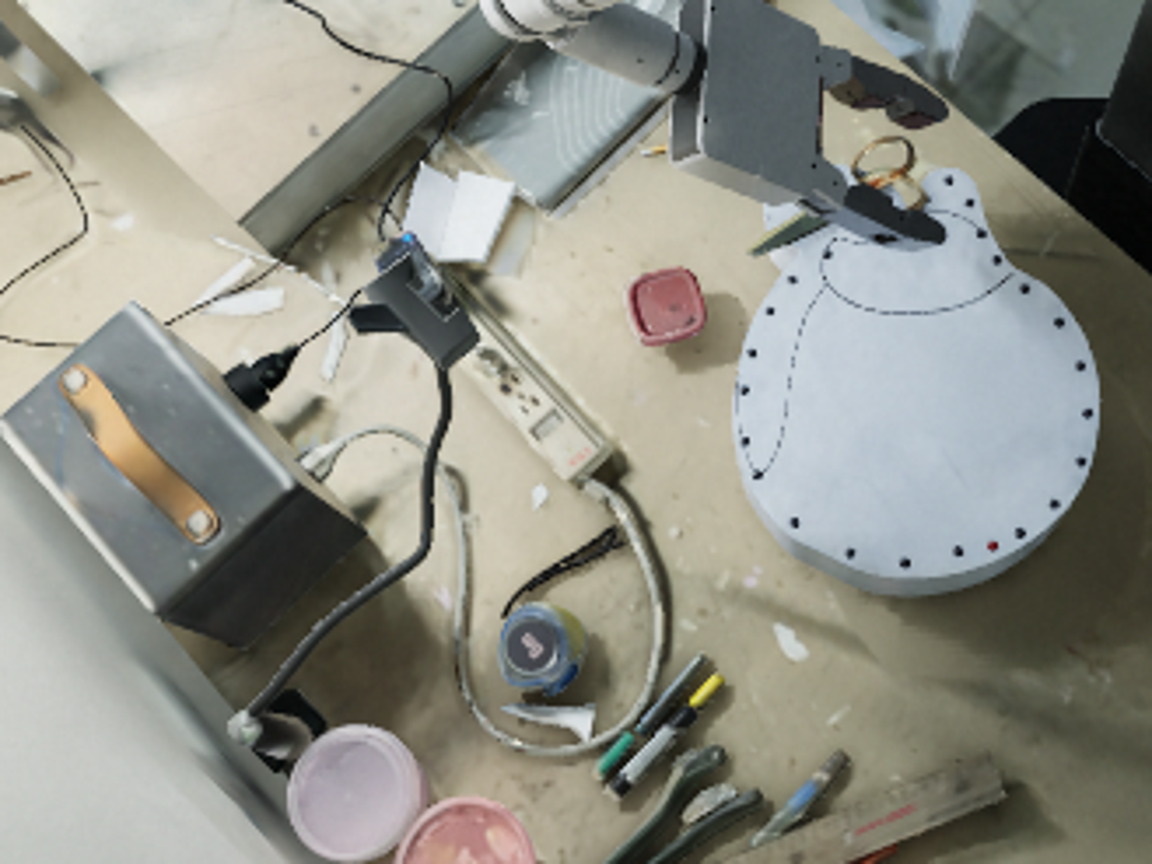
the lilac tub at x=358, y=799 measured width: 0.11 m.
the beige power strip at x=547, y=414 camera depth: 1.57 m.
